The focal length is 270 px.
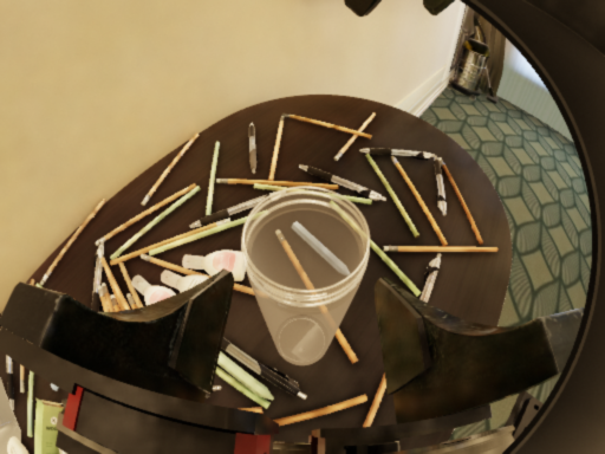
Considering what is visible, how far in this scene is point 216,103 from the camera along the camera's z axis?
0.49 meters

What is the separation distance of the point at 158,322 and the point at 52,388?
34.2cm

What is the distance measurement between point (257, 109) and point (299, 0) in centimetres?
29.4

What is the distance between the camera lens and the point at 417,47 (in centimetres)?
122.0

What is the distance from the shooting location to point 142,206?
38.1 cm

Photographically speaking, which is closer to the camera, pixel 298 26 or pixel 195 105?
pixel 195 105

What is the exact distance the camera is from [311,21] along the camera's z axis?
55.2 cm

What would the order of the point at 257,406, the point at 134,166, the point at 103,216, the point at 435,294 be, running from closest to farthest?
the point at 257,406
the point at 435,294
the point at 103,216
the point at 134,166

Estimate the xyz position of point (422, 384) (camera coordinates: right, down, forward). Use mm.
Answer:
(44, 58, 82)

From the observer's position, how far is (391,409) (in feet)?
0.74

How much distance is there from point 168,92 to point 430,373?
1.661 feet

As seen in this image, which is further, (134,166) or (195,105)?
(195,105)

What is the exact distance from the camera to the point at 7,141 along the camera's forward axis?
0.649 feet

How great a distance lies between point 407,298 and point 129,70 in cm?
46.0

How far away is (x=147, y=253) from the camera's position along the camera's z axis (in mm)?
331

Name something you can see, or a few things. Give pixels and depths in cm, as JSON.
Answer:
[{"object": "clear plastic jar", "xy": [317, 225], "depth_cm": 15.2}, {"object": "tan pencil", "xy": [281, 422], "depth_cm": 21.4}, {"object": "pen", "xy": [275, 380], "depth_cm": 23.7}]

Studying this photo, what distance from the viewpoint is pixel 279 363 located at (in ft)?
0.84

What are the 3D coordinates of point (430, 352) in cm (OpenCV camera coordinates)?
(4.4, 4.3, 8.0)
